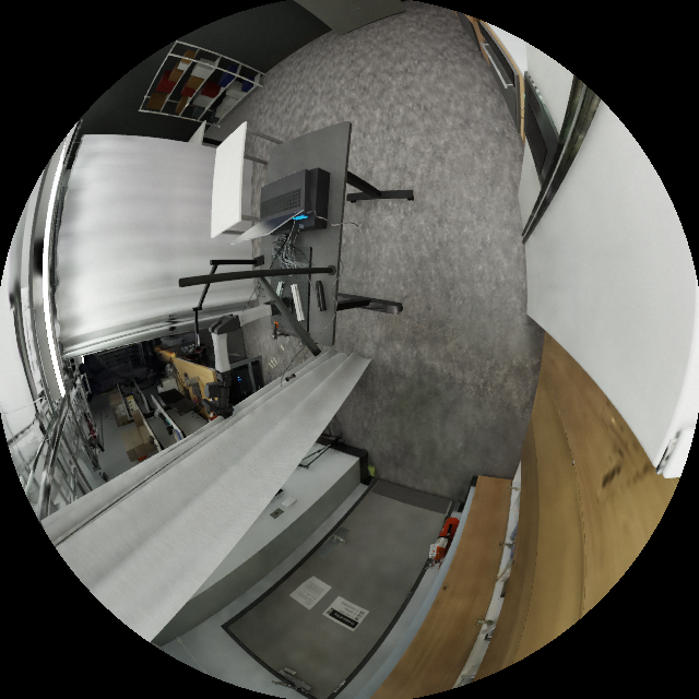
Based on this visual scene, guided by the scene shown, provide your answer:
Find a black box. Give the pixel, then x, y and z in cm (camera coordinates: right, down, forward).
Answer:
[320, 177], at (-13.5, -80.0, 93.8)

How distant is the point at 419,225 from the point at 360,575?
2.851 metres

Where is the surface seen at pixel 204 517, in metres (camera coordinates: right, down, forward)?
(-0.412, 0.477, 0.495)

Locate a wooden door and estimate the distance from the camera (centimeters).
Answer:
(553, 497), 58.8 centimeters

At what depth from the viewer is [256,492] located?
63.9 cm

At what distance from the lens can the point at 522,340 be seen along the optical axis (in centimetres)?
147.7

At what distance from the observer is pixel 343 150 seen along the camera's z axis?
0.907m

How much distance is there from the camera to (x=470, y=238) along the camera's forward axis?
1.528 meters

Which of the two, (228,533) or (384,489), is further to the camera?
(384,489)

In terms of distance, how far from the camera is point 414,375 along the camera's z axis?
2045 millimetres

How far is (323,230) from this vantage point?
3.572ft

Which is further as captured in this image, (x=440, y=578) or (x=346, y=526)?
(x=346, y=526)

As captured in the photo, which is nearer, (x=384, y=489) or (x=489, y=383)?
(x=489, y=383)

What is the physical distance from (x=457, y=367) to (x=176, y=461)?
6.245 feet

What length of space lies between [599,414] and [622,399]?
0.403 metres

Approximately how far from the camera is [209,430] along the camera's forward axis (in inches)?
37.16

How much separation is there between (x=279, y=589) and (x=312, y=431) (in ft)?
5.235

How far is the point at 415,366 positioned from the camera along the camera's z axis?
2.022 m

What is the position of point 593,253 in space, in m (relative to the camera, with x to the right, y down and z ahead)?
(0.495, -0.194, 0.290)
